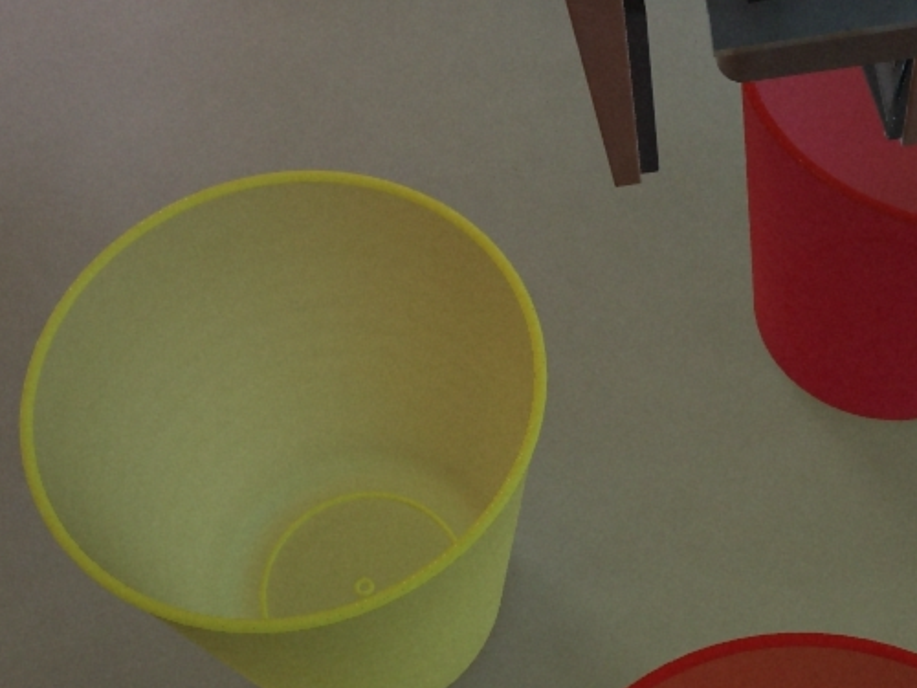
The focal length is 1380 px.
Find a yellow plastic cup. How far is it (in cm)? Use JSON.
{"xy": [314, 520], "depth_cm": 27.4}
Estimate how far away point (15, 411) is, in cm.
29.0
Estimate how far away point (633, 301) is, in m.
0.297
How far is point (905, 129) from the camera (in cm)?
21.2
